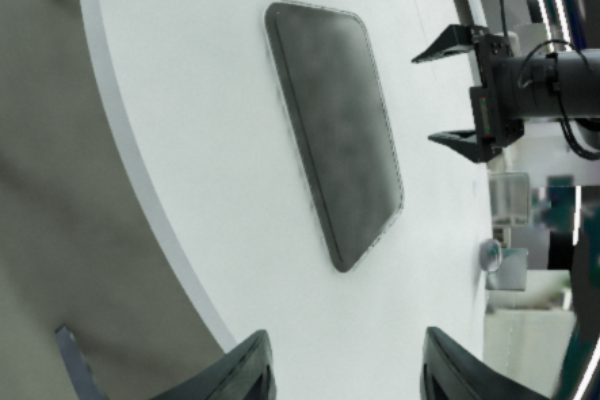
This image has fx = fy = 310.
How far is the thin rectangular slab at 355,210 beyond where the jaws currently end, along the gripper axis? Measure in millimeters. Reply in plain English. The approach-axis offset between the TCP and the thin rectangular slab at 355,210 is 191 mm.
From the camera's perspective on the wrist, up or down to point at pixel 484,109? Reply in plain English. To be aimed dead at pixel 484,109, I should move in my camera view up.
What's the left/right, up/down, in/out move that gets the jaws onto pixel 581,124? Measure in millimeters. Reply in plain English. The fingertips will meet pixel 581,124 after a gripper-frame move of 218 mm to the right, 71 mm up and 164 mm forward.
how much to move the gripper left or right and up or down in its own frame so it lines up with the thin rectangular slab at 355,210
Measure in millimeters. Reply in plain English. In gripper coordinates, pointing the fingers straight at the thin rectangular slab at 355,210 calls for a shift of 10 mm to the right and 24 mm down.
